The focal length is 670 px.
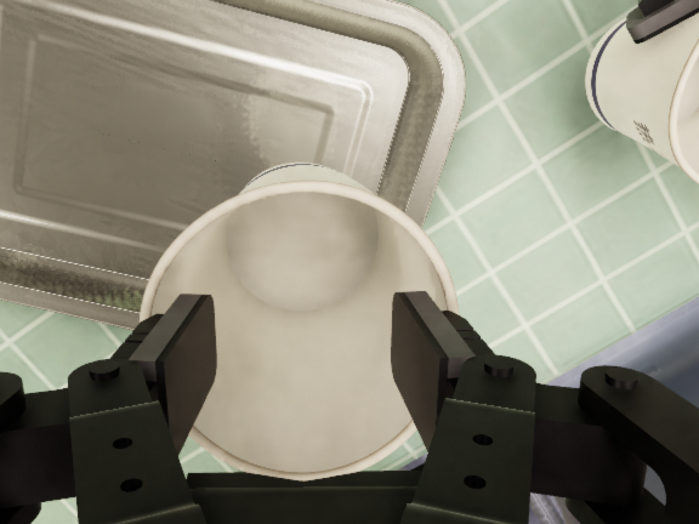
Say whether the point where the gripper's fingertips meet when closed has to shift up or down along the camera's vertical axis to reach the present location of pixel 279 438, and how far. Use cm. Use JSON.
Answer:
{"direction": "down", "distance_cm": 2.9}

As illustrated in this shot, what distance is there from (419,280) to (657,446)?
93mm

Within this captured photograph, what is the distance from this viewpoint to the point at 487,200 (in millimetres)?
353

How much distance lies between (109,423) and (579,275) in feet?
1.064

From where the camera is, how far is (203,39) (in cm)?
31.2

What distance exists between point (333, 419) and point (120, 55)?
0.216m

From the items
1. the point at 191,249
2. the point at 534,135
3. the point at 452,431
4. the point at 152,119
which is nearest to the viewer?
the point at 452,431

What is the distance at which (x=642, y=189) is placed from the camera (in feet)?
1.173

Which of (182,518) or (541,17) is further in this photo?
(541,17)

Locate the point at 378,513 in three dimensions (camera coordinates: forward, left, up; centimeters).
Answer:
(8.1, -0.3, -3.0)

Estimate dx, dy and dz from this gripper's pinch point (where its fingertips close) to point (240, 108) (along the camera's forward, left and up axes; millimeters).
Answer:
(170, 42, 92)

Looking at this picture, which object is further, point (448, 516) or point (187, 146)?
point (187, 146)

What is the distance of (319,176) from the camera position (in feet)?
0.585

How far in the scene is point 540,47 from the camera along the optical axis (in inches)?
12.93

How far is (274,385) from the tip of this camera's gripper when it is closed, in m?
0.044

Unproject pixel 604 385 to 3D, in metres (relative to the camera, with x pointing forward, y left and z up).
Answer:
(0.111, -0.041, -0.020)

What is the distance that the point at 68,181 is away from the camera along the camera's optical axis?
329 millimetres

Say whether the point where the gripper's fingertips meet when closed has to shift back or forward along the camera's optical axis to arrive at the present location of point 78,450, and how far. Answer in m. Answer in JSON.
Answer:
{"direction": "back", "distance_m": 0.074}

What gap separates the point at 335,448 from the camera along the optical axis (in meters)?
0.171

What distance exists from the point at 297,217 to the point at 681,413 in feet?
0.480

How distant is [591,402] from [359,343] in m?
0.104

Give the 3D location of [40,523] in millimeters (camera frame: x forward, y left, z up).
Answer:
(401, 189, -160)

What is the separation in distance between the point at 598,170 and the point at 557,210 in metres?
0.028

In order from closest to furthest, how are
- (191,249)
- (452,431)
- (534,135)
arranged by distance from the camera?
(452,431), (191,249), (534,135)

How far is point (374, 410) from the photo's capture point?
17.8 centimetres

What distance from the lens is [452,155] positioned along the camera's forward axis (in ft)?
1.126

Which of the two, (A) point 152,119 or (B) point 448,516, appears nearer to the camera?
(B) point 448,516
